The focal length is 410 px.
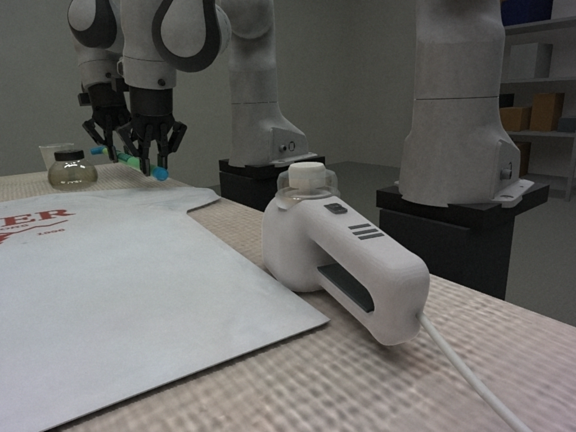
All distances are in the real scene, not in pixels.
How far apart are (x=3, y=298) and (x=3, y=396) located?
0.510 feet

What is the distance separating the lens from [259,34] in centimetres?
87.5

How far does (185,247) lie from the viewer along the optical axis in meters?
0.477

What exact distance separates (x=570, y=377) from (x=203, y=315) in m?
0.252

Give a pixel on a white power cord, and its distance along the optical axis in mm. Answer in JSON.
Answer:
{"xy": [480, 391], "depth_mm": 198}

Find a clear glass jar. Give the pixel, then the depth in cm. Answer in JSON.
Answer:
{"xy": [63, 175], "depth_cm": 82.2}

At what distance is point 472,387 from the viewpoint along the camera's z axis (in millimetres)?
203

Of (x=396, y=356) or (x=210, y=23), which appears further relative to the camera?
(x=210, y=23)

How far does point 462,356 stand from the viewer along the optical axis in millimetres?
272

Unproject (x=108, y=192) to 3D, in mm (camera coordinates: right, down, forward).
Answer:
(-346, -45, 786)

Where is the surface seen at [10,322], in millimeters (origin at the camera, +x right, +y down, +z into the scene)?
(-223, 85, 327)

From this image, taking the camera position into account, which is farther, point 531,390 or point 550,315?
point 550,315

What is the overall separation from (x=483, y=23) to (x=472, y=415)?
469 mm

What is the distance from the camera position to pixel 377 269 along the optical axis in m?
0.252

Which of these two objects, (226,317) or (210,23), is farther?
(210,23)

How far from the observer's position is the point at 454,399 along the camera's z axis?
0.769ft

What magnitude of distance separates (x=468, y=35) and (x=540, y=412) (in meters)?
0.437

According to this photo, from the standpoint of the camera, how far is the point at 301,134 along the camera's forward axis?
98.7 cm

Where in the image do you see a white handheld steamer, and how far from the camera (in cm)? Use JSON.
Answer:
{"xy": [359, 278], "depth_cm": 27.3}

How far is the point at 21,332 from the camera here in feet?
1.022
